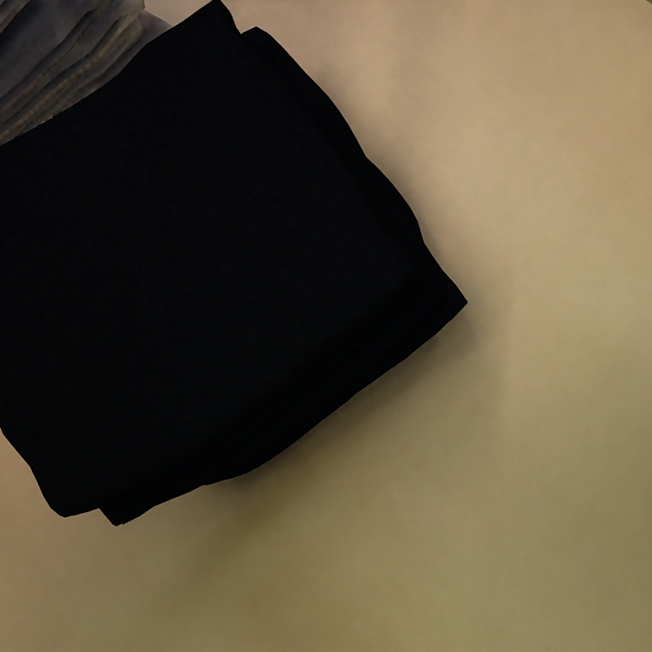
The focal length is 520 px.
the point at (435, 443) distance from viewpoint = 24.9 centimeters
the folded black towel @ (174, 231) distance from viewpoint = 20.0 centimeters
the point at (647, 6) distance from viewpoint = 27.2 centimeters
